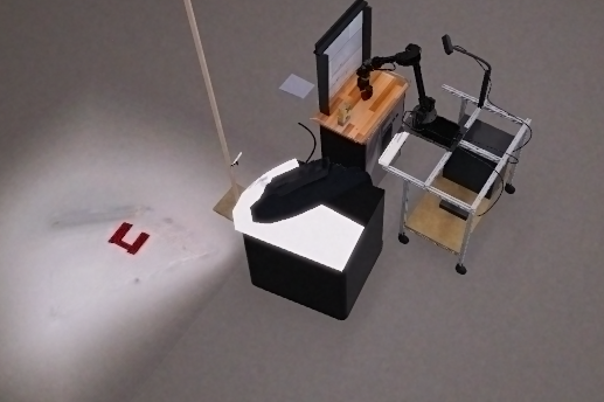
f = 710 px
Judging from the image, how far is the black box at (279, 260) from the black jacket at (290, 198)? I need it in m.
=> Going straight from the black box at (279, 260) to the black jacket at (290, 198) covers 0.26 meters.
How long is the black jacket at (290, 198), measured along its longest visible side? I need it in m.
=> The longest visible dimension of the black jacket at (290, 198) is 0.46 meters.
